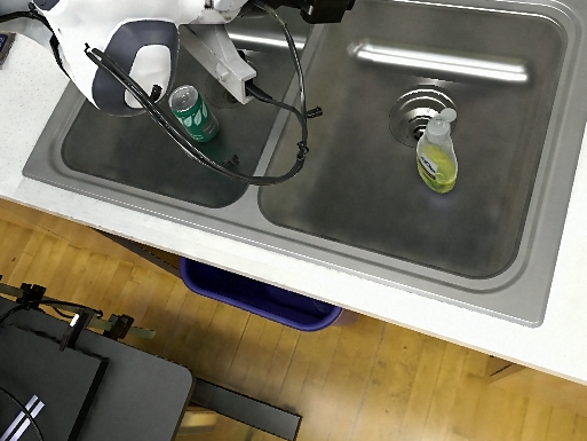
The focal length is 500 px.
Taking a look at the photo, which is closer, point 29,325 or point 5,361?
point 5,361

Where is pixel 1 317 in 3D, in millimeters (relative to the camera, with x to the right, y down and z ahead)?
(-457, 152, 788)

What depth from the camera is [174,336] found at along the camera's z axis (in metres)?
1.61

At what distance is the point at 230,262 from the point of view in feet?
2.33

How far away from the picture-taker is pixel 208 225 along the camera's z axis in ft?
2.41

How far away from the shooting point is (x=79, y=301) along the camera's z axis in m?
1.74

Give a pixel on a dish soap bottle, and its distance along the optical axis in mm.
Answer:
(435, 160), 729 mm

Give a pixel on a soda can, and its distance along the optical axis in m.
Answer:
(191, 108), 0.861 m

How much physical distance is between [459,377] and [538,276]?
867mm

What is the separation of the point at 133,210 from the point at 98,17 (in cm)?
40.6

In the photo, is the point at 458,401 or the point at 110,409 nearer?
the point at 110,409

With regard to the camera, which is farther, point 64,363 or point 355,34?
point 355,34

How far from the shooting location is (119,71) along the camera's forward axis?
1.383 feet

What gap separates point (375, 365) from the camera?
4.713 feet

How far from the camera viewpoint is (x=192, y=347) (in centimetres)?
158.3

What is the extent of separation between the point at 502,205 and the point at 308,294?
0.33 metres

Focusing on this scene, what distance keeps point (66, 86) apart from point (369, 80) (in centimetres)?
54.4

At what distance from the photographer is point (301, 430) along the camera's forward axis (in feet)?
4.67

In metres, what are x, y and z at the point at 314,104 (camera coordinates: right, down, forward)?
(0.035, -0.195, 0.847)
